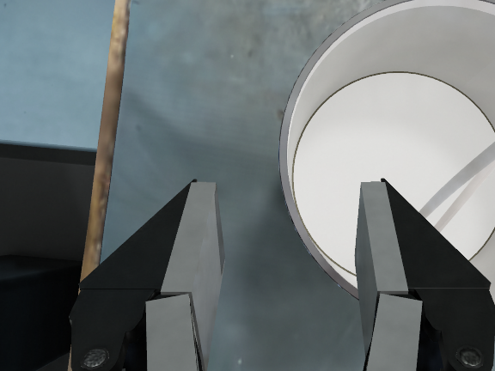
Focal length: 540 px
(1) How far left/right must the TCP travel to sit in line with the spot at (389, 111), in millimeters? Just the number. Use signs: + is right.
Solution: +44
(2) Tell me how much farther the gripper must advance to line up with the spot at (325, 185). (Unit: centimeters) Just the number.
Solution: 9.0
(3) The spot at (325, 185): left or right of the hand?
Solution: right
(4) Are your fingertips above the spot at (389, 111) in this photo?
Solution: no
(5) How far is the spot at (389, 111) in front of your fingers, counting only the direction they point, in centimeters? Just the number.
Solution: 11.2
